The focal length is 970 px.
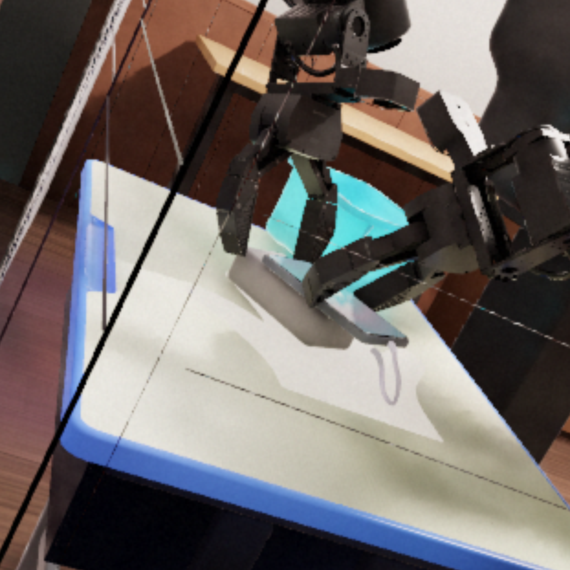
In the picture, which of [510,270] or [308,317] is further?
[308,317]

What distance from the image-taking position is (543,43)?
1231 mm

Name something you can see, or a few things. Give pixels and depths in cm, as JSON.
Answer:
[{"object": "grey power bank", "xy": [259, 281], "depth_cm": 95.8}, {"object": "phone", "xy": [352, 319], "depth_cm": 88.1}]

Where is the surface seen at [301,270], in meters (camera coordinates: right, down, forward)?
(0.016, -0.014, 0.960)

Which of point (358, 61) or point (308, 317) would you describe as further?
point (358, 61)

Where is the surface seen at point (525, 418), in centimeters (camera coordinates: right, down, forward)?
(36.9, 20.6, 147.0)

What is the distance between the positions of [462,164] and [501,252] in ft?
0.27

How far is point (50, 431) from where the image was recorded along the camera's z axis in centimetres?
200.0

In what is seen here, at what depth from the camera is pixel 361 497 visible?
0.68 m

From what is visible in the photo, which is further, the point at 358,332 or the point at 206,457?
the point at 358,332

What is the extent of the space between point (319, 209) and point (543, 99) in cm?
39.6

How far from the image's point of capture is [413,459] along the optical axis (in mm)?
784

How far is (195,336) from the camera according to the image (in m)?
0.81

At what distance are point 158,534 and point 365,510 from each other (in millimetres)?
164

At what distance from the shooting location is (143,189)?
3.843 feet

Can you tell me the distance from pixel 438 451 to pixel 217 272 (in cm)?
31.3

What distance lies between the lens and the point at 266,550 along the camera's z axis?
741 millimetres

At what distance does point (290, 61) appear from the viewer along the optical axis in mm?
1035
